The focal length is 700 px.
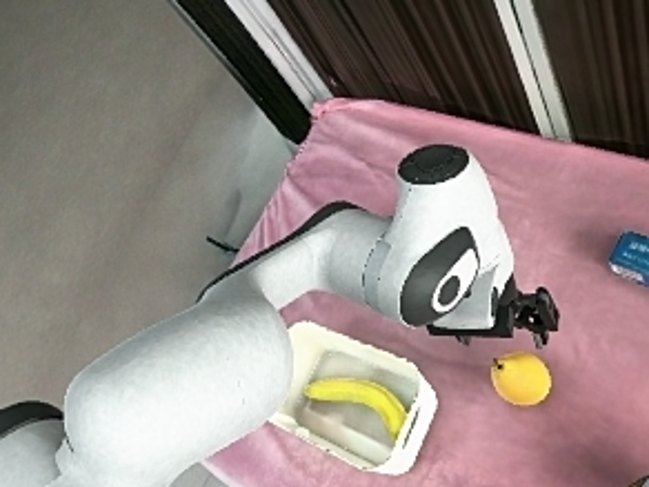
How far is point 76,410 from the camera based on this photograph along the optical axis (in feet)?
1.554

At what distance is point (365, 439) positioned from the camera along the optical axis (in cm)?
108.6

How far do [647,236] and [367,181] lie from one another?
465mm

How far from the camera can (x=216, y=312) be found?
54.3 centimetres

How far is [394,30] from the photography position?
49.12 inches

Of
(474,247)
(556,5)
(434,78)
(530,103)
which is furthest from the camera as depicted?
(434,78)

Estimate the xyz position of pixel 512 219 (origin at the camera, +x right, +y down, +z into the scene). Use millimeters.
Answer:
(292, -39, 1139)

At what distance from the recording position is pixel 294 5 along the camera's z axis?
5.064 feet

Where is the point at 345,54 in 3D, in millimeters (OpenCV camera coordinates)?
(43, -427, 1585)

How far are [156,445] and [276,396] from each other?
0.107 m

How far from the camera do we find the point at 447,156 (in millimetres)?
695

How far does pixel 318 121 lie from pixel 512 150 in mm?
396

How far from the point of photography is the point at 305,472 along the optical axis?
1107mm

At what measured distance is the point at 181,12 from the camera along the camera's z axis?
1.812 metres

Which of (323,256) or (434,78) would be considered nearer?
(323,256)

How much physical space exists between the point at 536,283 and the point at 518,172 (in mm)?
196

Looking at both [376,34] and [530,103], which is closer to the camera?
[530,103]
